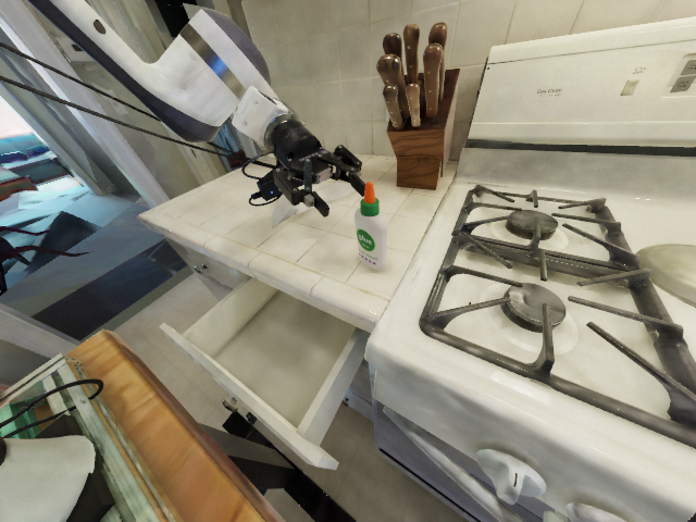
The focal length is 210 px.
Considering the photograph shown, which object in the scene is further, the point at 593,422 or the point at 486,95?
the point at 486,95

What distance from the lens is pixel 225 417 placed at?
1024mm

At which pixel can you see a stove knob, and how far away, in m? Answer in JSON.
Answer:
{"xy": [508, 488], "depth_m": 0.207}

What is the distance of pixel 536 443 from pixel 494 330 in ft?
0.42

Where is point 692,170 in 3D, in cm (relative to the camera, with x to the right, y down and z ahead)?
(63.9, -16.9, 39.3)

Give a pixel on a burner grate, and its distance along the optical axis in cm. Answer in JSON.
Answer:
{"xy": [671, 350], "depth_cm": 23.0}

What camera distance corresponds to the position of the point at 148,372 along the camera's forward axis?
0.41 metres

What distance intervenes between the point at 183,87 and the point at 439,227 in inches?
18.70

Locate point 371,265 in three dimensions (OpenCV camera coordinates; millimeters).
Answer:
(40, 8, 358)

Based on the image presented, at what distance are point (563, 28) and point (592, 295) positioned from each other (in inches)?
20.92

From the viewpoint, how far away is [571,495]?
205 millimetres

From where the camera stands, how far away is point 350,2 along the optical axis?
55.6cm

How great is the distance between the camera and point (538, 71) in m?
0.41

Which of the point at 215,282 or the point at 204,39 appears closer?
the point at 204,39

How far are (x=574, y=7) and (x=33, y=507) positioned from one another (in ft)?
3.51

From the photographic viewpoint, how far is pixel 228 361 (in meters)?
0.46

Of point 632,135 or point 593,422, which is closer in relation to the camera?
point 593,422

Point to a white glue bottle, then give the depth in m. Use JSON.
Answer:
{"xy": [368, 246], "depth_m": 0.333}

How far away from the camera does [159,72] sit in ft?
0.93

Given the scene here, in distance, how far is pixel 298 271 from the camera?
38.1cm
